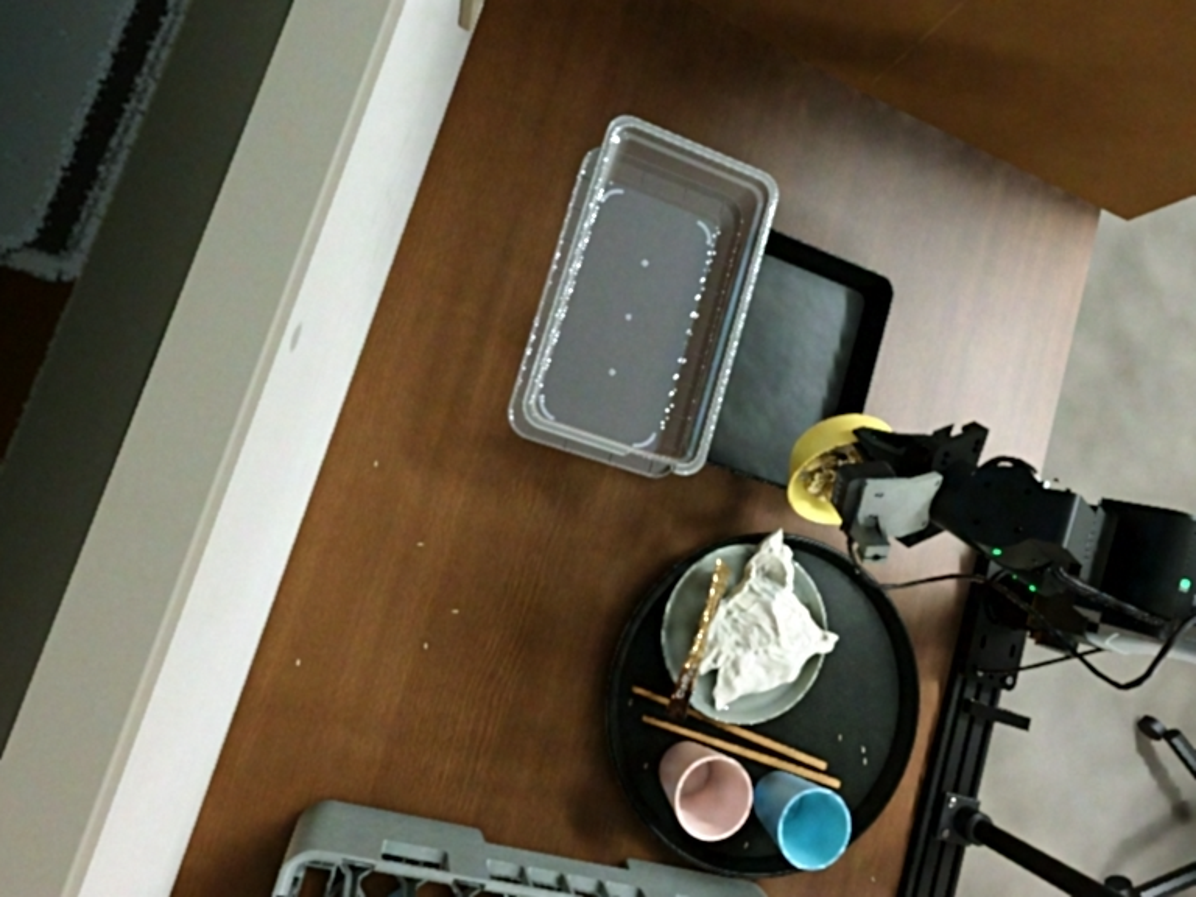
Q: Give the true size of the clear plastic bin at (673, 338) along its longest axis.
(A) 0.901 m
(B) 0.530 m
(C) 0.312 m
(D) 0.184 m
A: (C)
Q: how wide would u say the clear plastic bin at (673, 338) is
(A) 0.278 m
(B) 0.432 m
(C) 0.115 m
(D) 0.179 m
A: (D)
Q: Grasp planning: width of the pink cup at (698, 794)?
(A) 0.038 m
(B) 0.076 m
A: (B)
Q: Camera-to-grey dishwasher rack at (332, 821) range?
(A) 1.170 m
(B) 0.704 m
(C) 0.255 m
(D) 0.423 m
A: (B)
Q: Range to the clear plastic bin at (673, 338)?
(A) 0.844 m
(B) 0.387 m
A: (A)
